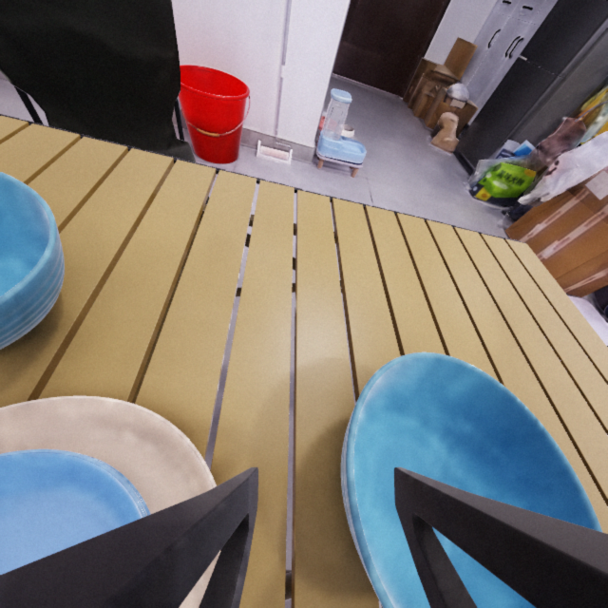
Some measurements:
The point at 473,266 vs the point at 303,462: is the first one farther from the camera? Answer in JSON.
Answer:
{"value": true}
distance camera the point at 146,161
Measure in inches. Roughly is fine. Answer in JSON.
Answer:
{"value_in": 12}
Compute the depth of the point at 330,472 in camera coordinates. Measure in inches. Roughly is fine. Answer in JSON.
Answer:
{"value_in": 6}
Given 10 inches, is the point at 145,103 nearer the camera than that? Answer in JSON.
Answer:
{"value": false}
How far away does the point at 573,449 sit from the point where this was shot, in inches? Roughly is fine. Answer in JSON.
Answer:
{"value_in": 9}
